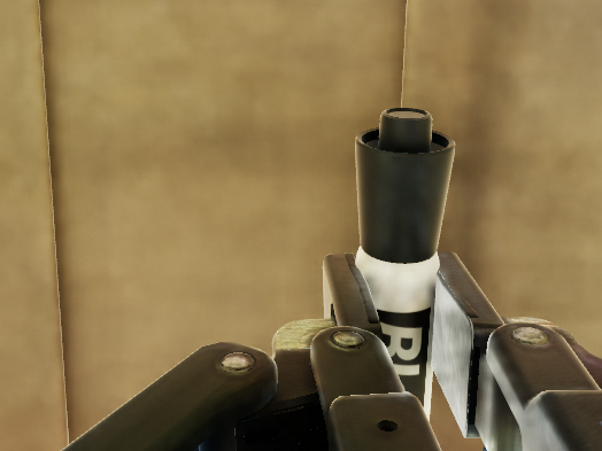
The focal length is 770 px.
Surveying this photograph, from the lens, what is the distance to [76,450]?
0.097 metres

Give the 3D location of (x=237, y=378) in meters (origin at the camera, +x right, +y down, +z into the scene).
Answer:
(-0.009, 0.022, 0.114)

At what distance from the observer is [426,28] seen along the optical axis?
17.8 cm

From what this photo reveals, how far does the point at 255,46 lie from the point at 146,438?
108mm

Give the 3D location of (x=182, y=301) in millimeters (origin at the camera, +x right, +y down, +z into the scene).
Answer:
(-31, 20, 203)

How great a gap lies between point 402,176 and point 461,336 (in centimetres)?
3.0

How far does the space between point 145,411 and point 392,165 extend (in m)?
0.064

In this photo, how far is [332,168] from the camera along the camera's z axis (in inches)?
7.58

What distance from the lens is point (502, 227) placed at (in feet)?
0.641

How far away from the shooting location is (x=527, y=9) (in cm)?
17.8

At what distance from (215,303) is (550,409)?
11.5 cm

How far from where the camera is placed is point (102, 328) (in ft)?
0.670

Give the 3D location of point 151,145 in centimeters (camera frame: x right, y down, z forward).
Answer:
(-3.7, -2.0, 18.8)

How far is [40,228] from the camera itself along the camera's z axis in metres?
0.190

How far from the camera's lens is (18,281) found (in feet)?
0.637

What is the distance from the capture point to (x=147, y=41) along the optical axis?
0.180 meters
